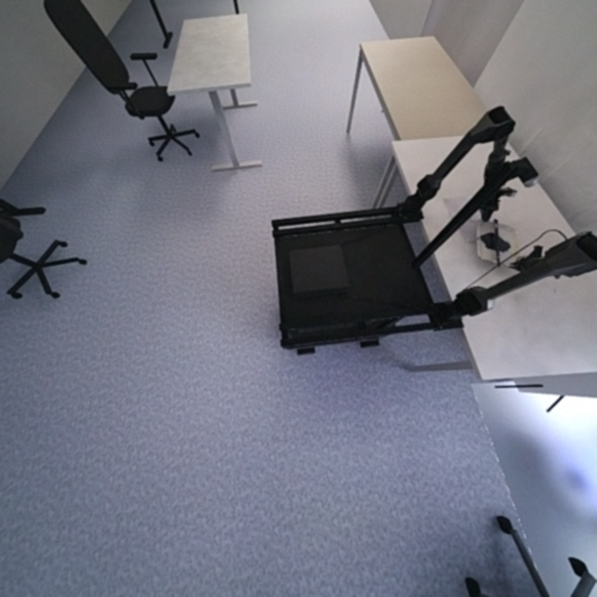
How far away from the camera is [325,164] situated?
2.346m

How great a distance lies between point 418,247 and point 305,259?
147.0cm

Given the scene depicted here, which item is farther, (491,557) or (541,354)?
(491,557)

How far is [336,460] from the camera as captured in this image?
129.3 cm

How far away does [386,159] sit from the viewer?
2347 mm

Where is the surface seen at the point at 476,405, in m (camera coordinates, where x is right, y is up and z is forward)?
(1.245, -0.748, 1.382)

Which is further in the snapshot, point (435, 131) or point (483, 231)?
point (435, 131)

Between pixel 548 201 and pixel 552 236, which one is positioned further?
pixel 548 201

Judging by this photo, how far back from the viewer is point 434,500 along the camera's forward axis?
47.39 inches

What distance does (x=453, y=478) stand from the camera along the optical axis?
1.238 m

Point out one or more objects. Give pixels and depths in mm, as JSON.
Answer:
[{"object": "box", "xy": [317, 261], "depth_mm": 948}, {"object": "white paint tray", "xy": [482, 243], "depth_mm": 970}]

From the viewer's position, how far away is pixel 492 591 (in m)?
1.059

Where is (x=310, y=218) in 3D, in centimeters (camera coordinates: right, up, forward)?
(6.5, 44.7, 110.6)

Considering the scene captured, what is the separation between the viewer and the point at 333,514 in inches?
47.05

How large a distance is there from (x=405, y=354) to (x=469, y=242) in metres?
0.877

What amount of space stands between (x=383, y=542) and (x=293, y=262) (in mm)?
1681

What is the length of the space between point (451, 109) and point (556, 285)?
1437 mm

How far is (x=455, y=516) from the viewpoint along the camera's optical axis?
3.852 ft
